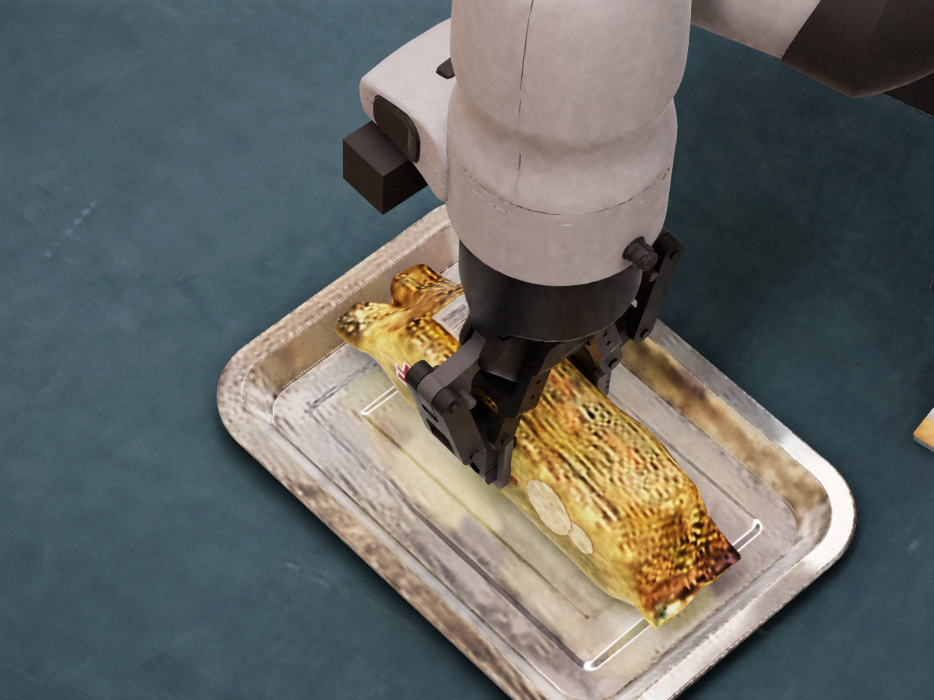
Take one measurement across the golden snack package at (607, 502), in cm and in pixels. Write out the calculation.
Physical size ≈ 6.4 cm
Edges: (561, 549), (664, 445)
Size in the image = √((664 - 561)² + (549 - 445)²) = 146 px
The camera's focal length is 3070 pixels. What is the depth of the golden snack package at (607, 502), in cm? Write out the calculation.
Depth = focal length × physical size / size in the image = 3070 × 6.4 / 146 = 134.6 cm
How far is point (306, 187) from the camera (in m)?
1.460
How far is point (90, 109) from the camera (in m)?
1.484
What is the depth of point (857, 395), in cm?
140.1
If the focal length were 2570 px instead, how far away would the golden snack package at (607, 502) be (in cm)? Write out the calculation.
Depth = focal length × physical size / size in the image = 2570 × 6.4 / 146 = 112.7 cm
